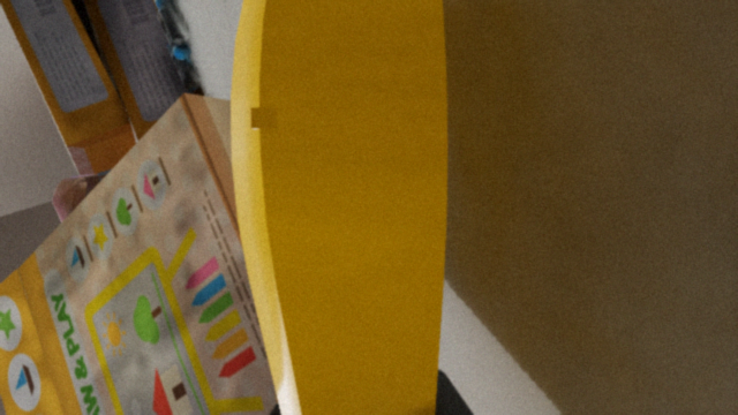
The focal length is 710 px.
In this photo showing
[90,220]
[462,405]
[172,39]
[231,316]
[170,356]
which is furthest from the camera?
[172,39]

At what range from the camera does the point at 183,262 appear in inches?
13.65

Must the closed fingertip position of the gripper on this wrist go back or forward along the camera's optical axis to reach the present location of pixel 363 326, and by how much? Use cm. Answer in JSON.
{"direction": "back", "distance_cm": 4.9}

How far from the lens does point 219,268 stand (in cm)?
33.1

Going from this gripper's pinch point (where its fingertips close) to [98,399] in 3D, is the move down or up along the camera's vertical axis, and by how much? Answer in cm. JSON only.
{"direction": "down", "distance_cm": 7.8}

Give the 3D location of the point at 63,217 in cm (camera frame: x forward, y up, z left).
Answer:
(52.8, -0.7, 22.8)

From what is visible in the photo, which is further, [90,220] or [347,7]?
[90,220]

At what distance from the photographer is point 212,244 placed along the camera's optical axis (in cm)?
33.4

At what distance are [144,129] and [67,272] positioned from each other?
0.633 feet

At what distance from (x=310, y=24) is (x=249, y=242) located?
0.015 m

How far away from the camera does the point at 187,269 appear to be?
13.59 inches

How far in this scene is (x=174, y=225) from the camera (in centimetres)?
35.1

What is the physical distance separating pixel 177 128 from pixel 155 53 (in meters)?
0.293

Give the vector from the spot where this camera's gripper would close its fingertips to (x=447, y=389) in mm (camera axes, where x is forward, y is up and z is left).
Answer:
(-8, 5, -11)

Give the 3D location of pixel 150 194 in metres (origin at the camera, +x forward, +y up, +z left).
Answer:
(0.363, 0.007, 0.112)

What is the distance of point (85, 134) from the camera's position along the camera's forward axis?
574 millimetres

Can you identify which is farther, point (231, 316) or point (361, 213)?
point (231, 316)

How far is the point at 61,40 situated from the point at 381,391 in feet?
2.066

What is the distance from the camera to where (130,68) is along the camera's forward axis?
60.1cm

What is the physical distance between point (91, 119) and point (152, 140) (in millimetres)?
251

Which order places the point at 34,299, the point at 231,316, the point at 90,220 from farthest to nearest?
the point at 34,299 → the point at 90,220 → the point at 231,316

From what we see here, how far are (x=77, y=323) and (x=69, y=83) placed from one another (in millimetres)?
267

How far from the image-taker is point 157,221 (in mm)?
359

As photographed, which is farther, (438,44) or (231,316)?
(231,316)

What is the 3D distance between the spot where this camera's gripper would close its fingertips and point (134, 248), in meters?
0.298

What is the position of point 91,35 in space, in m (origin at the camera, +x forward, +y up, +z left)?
(0.686, 0.168, 0.270)

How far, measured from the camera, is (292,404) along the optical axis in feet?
0.198
